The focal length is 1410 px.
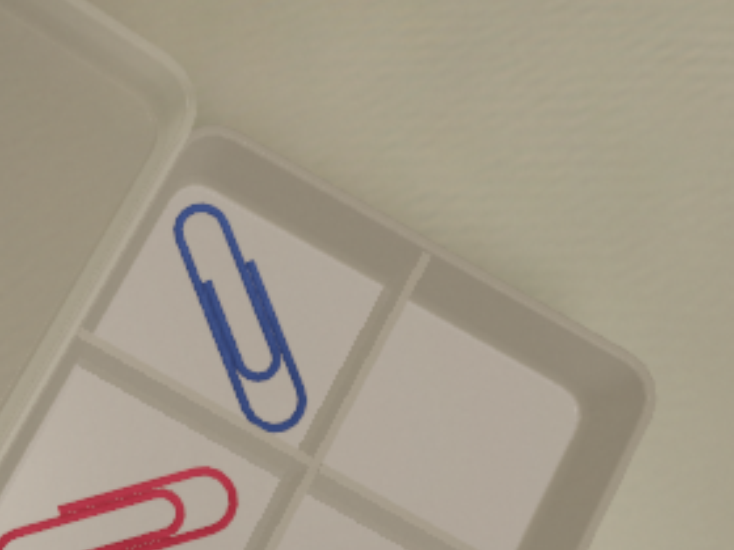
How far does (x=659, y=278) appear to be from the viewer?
0.176m

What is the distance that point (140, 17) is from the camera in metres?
0.168

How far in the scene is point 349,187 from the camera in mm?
169

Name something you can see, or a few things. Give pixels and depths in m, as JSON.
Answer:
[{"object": "blue paper clip", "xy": [276, 339], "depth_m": 0.159}, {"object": "pink paper clip", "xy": [142, 496], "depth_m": 0.151}]

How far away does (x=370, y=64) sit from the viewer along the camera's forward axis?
6.83 inches

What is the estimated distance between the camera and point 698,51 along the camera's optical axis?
0.603ft

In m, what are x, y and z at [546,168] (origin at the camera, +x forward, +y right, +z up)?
(0.176, 0.021, 0.013)

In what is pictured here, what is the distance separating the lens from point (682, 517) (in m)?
0.170

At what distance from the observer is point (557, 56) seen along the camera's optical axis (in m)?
0.179

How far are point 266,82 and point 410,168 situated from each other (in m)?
0.020

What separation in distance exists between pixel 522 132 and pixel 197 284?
0.045m

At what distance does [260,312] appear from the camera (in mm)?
159

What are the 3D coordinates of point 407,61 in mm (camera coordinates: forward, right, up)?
(175, 5, 26)
